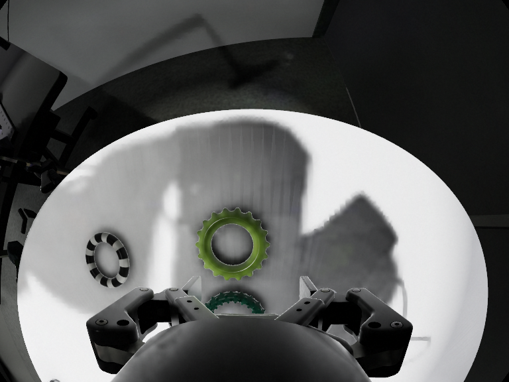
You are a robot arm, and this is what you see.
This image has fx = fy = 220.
### Work out how much the end effector should move sideways and vertically to point at the green ring at (x=228, y=298). Answer in a sentence.
Jog 2.0 centimetres to the left and 1.6 centimetres down.

### Which of these is nearer to the robot's fingertips: pixel (x=363, y=190) or pixel (x=230, y=253)? Tell me briefly.
Pixel (x=230, y=253).

### In the wrist camera image, what side-to-side and up-down translation aligns the tool tip with pixel (x=411, y=233)? Answer in a sentence.
It needs 17.8 centimetres to the right and 3.5 centimetres up.

### How far must the end effector move forward until its tips are level with the green ring at (x=228, y=298)? Tell me briefly.
0.7 centimetres along the approach axis.

### how much further does the gripper need to advance to be level with pixel (x=411, y=233)
Tell me briefly.
Around 1.9 centimetres to go.

